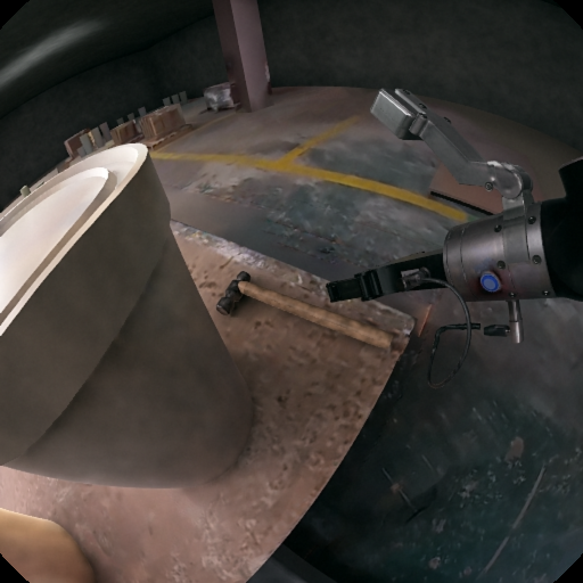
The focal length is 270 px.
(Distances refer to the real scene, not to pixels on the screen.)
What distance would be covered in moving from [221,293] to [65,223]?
1.332ft

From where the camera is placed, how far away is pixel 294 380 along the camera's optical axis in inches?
15.29

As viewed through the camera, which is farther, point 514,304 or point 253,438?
point 253,438

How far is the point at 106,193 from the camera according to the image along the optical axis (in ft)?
0.413

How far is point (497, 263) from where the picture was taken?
121mm

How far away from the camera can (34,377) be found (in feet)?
0.210

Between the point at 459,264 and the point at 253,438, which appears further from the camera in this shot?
the point at 253,438

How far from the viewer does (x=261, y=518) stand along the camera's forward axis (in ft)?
0.853

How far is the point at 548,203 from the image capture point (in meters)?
0.091

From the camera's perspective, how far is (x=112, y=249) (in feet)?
0.310

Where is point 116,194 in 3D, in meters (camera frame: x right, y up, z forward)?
(-0.077, 0.043, 0.096)

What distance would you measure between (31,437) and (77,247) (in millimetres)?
86

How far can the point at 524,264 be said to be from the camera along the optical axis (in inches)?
4.12

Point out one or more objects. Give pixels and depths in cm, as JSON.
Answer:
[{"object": "hammer", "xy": [288, 303], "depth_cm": 44.6}, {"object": "bucket", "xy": [122, 400], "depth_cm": 11.5}]

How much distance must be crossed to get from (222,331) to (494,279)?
0.419 m

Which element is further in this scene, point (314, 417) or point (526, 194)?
point (314, 417)

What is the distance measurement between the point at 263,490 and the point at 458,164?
15.71 inches

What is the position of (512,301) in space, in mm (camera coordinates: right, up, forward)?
(144, -6, 134)
